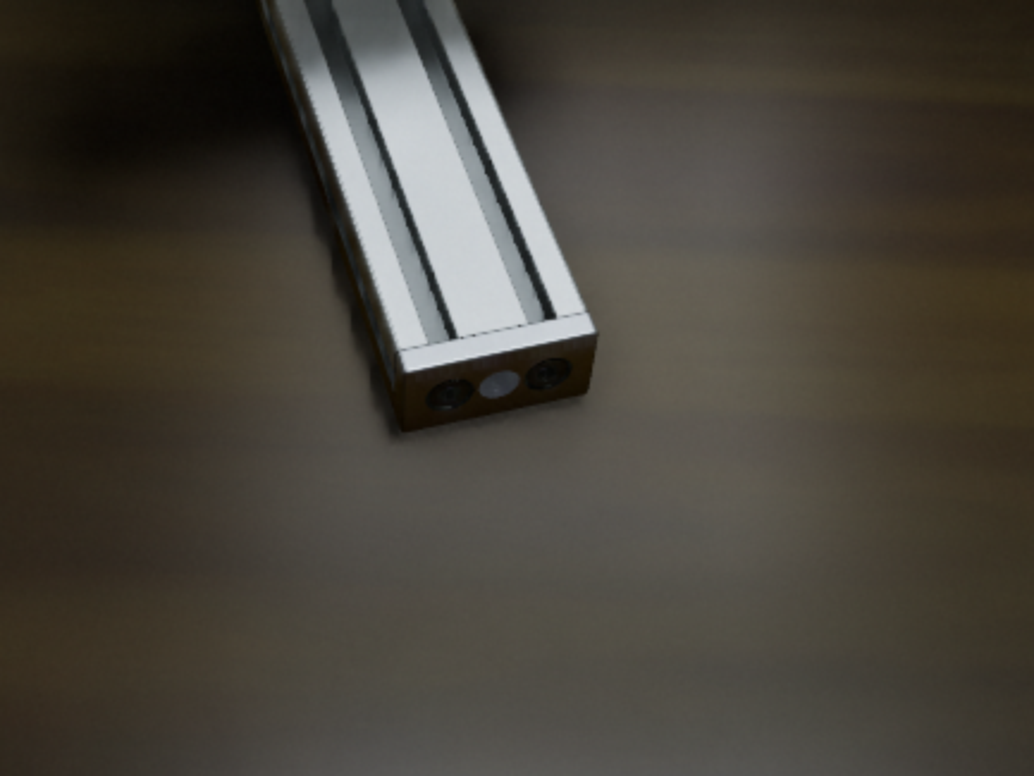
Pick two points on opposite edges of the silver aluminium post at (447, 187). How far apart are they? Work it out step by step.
Physical size ~ 6.4 cm
Edges: (332, 227), (524, 162)
Apparent size = sqrt((524 - 332)**2 + (227 - 162)**2) = 203 px
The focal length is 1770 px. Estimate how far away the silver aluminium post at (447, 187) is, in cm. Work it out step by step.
Distance = focal length * physical size / apparent size = 1770 * 6.4 / 203 = 55.8 cm
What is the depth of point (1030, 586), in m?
0.499
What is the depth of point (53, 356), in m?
0.539
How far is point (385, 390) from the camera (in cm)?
53.4
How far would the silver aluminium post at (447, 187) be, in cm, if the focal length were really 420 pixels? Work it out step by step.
Distance = focal length * physical size / apparent size = 420 * 6.4 / 203 = 13.2 cm
